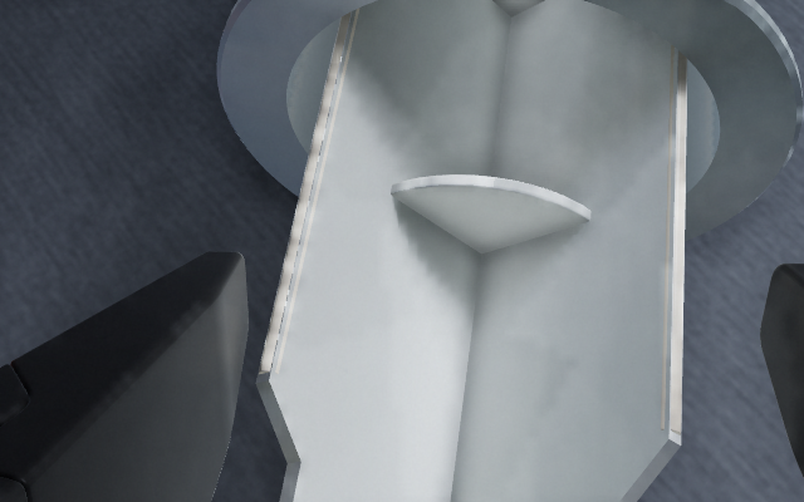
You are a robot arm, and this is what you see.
### What's the left-right separation from the fingertips to the point at (783, 236)? Report lengths in m.
0.058 m right

### Horizontal alignment with the point at (714, 108) requires moving which way, left or right?
right

### Is the point at (28, 87) positioned less than 0.079 m from the arm's fingertips? Reply YES or NO.
NO

### Up or down from the gripper's aim in the wrist cam: how far to the point at (714, 108)? Report lengths in m.
0.006 m up

### find the forward offset of the point at (714, 108) from the fingertips along the gripper's pointing direction
Report lengths in m.
0.051 m

